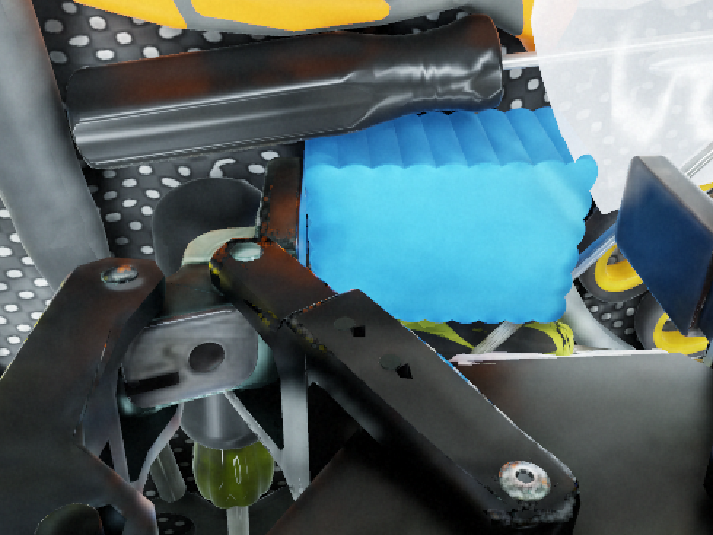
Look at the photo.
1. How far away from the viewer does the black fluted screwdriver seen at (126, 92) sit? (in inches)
5.9 in
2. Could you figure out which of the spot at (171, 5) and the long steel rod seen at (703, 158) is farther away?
The long steel rod seen at (703, 158)
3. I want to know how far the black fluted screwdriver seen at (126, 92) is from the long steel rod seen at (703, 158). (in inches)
5.2 in
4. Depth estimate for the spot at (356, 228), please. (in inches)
6.5 in
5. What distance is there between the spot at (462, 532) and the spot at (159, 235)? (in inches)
4.6 in
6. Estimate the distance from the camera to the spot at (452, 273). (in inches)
6.7 in
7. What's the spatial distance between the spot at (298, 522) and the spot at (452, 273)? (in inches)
4.2 in
